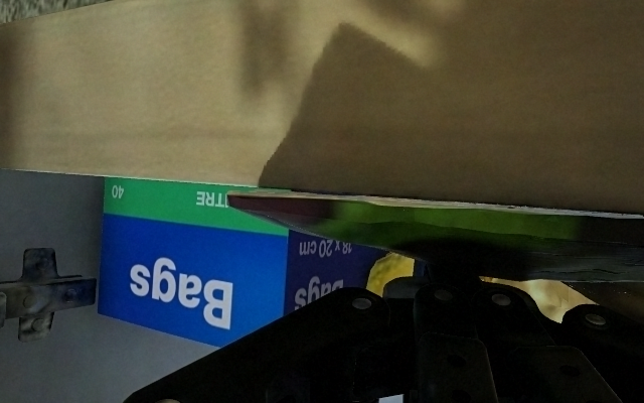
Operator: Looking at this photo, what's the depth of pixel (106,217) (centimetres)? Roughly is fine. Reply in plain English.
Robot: Maybe 33 centimetres.
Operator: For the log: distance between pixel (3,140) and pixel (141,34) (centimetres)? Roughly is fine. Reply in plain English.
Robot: It's about 10 centimetres.
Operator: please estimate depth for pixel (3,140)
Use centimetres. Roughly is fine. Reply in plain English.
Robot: The camera is 26 centimetres from pixel (3,140).
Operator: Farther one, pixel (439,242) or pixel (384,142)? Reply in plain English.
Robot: That's pixel (384,142).
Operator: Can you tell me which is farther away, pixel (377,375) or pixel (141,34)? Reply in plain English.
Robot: Pixel (141,34).
